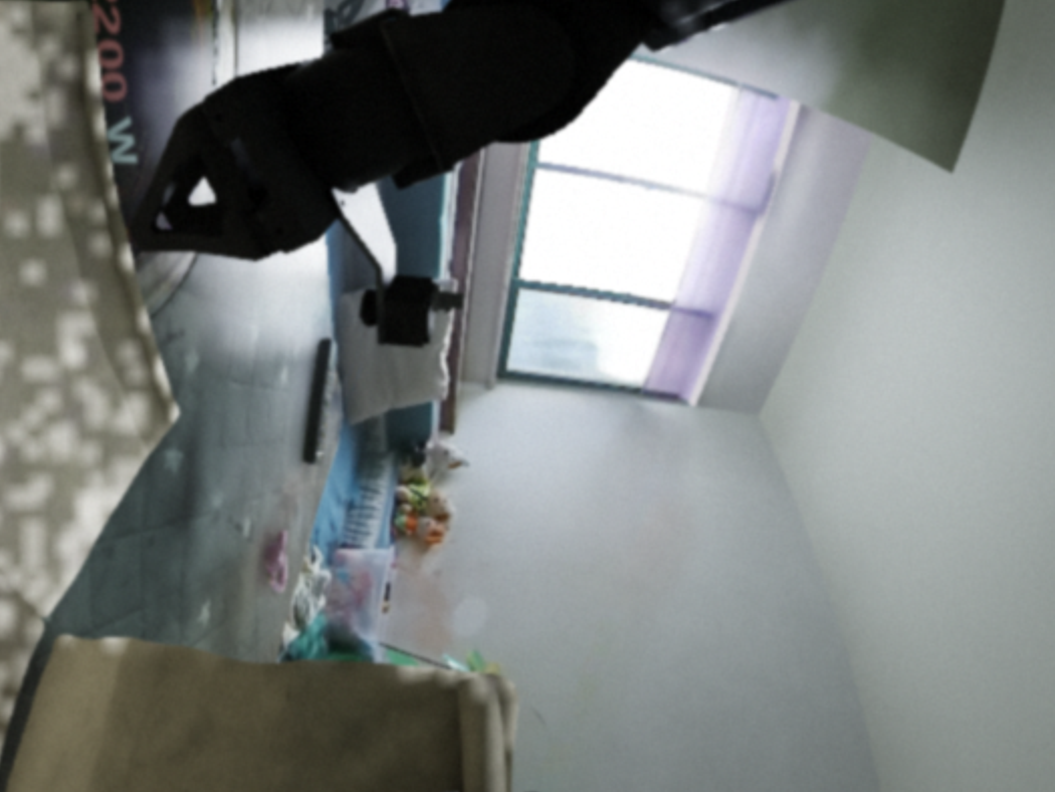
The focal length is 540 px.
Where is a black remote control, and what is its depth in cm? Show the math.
Location: (318, 407)
Opposite edges: (311, 463), (328, 337)
Size in the image = √((328 - 311)² + (463 - 337)²) = 127 px
Actual size ≈ 15.2 cm
Depth = focal length · actual size / size in the image = 540 · 15.2 / 127 = 64.6 cm
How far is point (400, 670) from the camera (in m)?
0.125
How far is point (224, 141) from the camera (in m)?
0.140
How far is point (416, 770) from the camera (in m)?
0.106
